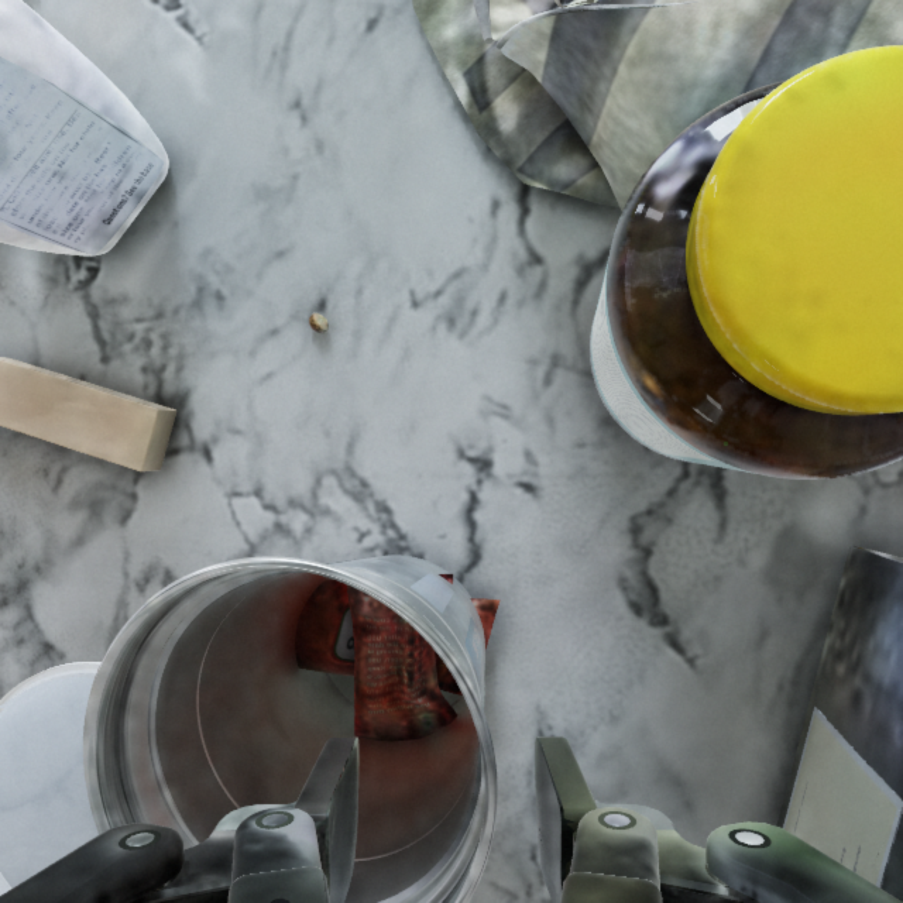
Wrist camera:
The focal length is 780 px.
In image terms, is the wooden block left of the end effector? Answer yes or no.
yes

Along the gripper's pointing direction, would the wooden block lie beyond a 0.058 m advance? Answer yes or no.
yes

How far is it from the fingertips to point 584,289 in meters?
0.181 m

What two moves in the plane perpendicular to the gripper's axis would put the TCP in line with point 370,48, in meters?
0.030 m left / 0.223 m up

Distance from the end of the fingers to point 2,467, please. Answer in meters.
0.247 m

